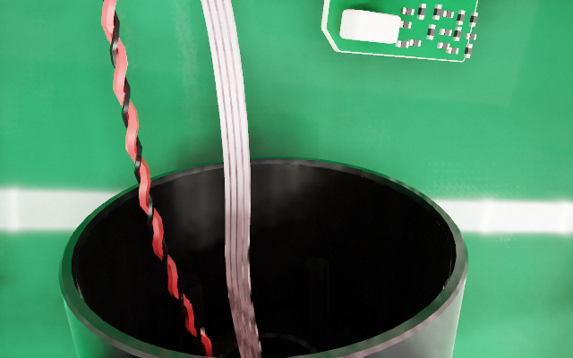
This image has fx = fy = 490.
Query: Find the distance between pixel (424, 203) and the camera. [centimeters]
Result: 7.8 centimeters.
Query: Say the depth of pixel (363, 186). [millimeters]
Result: 89 millimeters.
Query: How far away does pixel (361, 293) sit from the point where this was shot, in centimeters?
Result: 9.7 centimeters.
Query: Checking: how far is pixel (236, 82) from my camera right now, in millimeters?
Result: 64 millimeters.
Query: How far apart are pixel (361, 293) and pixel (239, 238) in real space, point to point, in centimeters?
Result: 3.6 centimeters.
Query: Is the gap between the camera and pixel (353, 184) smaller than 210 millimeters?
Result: Yep.
